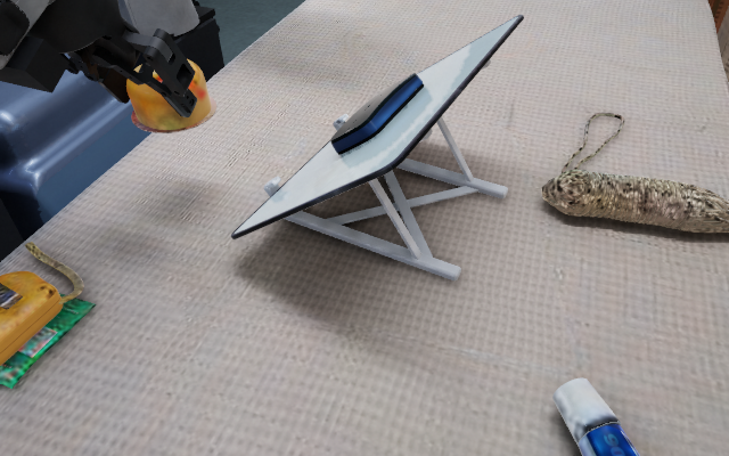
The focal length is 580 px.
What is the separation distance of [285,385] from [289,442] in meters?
0.05

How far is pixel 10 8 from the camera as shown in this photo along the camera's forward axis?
0.36m

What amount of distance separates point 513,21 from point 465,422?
38.4 cm

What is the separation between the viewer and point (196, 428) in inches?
16.92

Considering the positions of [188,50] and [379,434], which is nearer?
[379,434]

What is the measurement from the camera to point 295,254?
0.57m

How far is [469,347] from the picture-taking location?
48.1cm

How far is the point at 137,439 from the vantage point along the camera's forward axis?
42.4cm

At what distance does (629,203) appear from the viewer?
56.9 cm

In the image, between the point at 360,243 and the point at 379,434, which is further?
the point at 360,243

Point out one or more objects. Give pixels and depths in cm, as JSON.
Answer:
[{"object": "folding stand", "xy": [414, 255], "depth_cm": 54.6}, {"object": "whiteboard", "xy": [349, 170], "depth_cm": 45.7}, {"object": "dark rounded block", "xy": [376, 113], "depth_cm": 51.1}, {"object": "orange tape measure", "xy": [26, 310], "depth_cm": 47.2}, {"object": "green packet", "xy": [26, 355], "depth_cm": 47.5}]

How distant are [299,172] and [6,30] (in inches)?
11.60

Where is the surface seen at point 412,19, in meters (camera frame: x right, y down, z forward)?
(0.085, -0.366, 1.019)

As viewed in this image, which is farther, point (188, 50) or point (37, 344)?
point (188, 50)

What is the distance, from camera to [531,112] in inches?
30.28

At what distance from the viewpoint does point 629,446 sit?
38.0 cm

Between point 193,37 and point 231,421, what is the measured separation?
766mm

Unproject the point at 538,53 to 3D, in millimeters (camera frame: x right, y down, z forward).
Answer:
(273, -274, 907)
